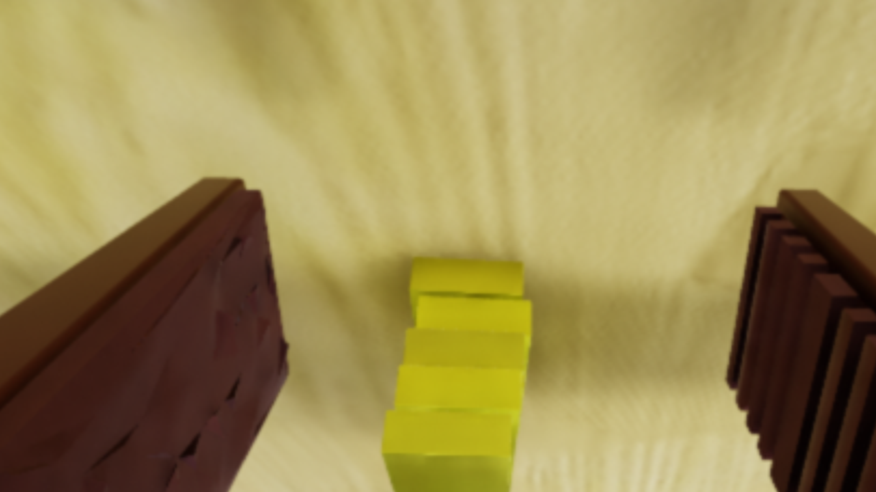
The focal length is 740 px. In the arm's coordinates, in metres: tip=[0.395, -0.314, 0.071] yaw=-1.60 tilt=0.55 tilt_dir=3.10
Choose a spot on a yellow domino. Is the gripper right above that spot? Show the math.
Yellow domino: pixel (458, 484)
Where the gripper would land: (520, 53)
Error right in the picture ≈ -0.008 m
Error up in the picture ≈ -0.059 m
Picture right, in the arm's axes = (cos(yaw), sin(yaw)) = (cos(-1.60), sin(-1.60)) = (-0.029, -1.000)
Picture up, in the arm's axes = (-sin(yaw), cos(yaw)) = (1.000, -0.029)
Move = error right × picture right + error up × picture up = -0.008 × (-0.029, -1.000) + (-0.059) × (1.000, -0.029) = (-0.059, 0.010) m
Target = tip + move = (0.395, -0.314) + (-0.059, 0.010) = (0.336, -0.304) m
Distance to move = √((-0.059)² + 0.010²) = 0.060 m
Lined up (within 0.02 m)? 0.060 ≥ 0.02, so no
